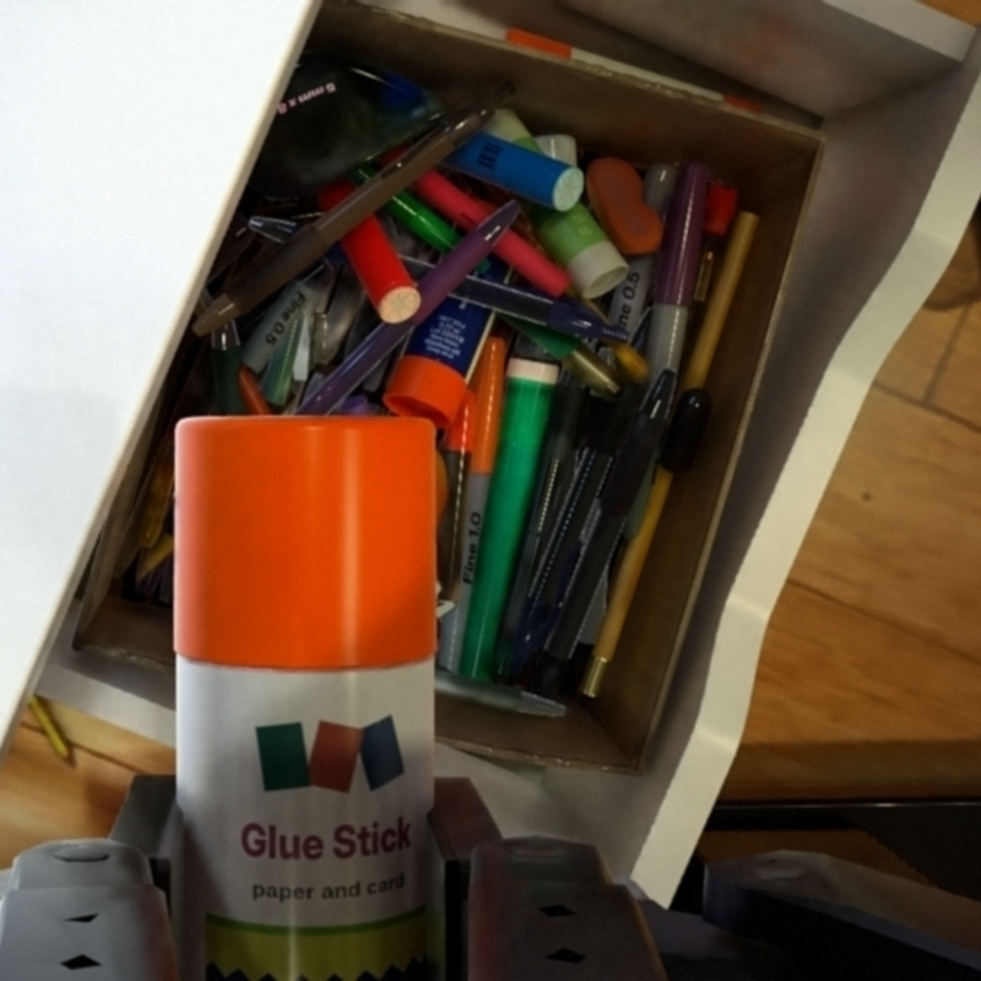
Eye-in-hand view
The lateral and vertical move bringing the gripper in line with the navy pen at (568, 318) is 10 cm right and 9 cm up.
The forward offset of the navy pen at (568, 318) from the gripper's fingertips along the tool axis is 36 cm.
